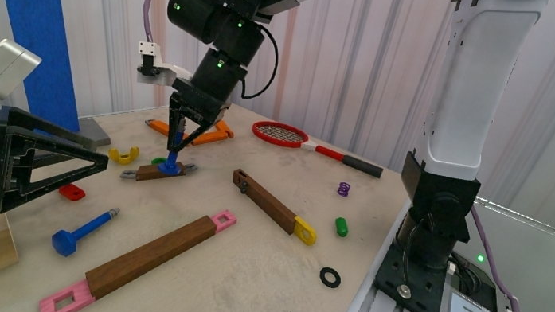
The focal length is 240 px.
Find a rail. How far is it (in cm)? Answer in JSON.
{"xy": [91, 287], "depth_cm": 23.7}
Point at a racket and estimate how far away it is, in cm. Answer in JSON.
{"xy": [372, 169], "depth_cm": 55.0}
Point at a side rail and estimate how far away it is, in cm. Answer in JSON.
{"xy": [268, 202], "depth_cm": 38.4}
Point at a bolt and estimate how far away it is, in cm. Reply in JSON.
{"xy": [170, 169], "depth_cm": 34.5}
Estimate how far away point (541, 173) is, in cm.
47.4
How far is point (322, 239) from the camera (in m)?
0.360
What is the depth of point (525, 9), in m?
0.218
